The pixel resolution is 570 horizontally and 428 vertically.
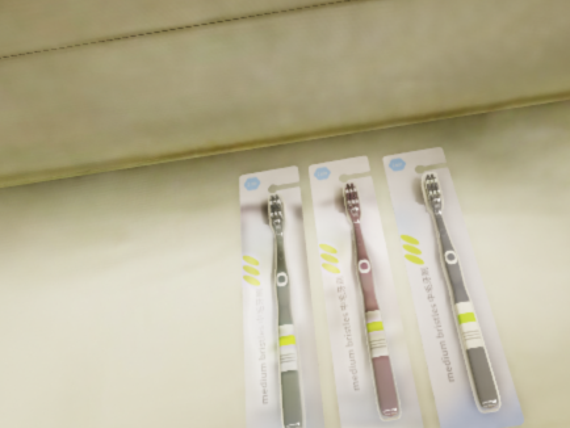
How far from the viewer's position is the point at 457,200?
39.8 centimetres

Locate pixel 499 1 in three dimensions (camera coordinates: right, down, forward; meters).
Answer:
(0.163, -0.161, 0.356)

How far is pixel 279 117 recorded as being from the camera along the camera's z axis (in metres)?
0.460

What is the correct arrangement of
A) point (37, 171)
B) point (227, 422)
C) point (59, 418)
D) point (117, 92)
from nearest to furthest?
point (227, 422) < point (59, 418) < point (117, 92) < point (37, 171)

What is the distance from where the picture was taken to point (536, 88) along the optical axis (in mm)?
436

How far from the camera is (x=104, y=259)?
44.3 cm

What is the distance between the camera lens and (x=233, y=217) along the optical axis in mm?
438

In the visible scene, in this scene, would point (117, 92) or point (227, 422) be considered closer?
point (227, 422)

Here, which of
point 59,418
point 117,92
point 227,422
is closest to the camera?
point 227,422

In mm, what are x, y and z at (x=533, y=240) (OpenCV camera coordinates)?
(198, 21, 366)

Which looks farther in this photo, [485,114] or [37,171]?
[37,171]

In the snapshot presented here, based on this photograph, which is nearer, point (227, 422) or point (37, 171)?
point (227, 422)

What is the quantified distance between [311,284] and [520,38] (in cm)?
26.5

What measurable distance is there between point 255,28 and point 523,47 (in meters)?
0.223

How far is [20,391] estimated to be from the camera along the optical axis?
1.301 feet

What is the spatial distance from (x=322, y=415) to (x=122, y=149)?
31.3cm

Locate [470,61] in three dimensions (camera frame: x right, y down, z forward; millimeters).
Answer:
(160, -131, 405)

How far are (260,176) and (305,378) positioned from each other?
187 mm

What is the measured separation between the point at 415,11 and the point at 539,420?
30.4 cm

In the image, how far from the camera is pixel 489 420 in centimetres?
30.7

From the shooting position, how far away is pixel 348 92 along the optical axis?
0.434 m

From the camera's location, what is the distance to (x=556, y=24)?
0.374 m

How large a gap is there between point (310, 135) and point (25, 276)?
28.4cm
